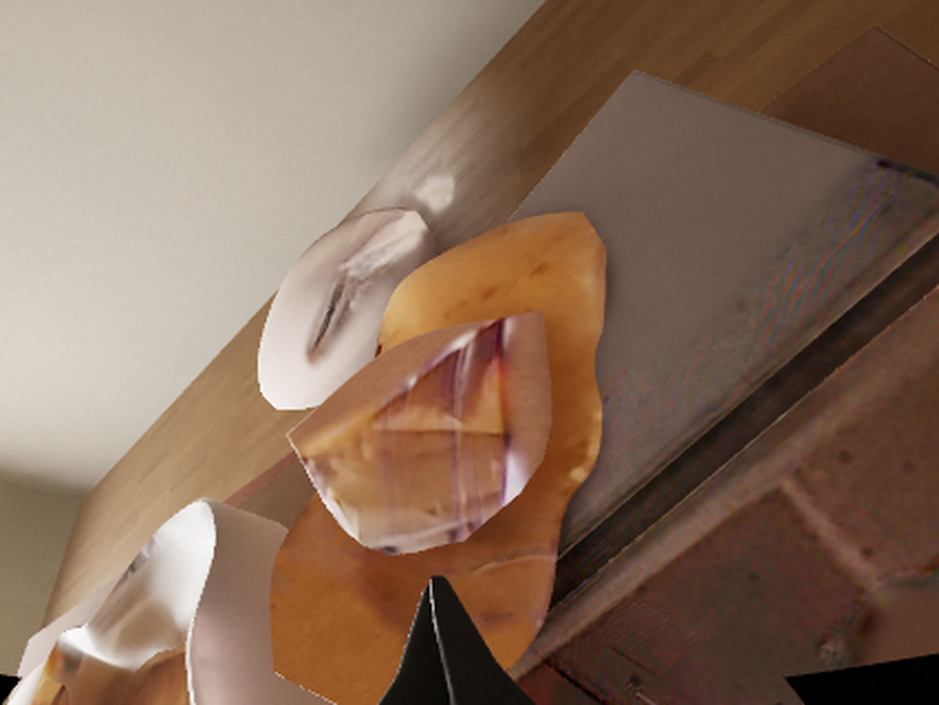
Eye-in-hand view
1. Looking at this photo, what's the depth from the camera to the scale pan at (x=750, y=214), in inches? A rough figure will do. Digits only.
11
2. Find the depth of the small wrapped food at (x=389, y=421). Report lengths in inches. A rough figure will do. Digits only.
14
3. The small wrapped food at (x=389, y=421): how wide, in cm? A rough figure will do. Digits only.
15
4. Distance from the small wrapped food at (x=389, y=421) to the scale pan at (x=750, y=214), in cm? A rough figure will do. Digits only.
22
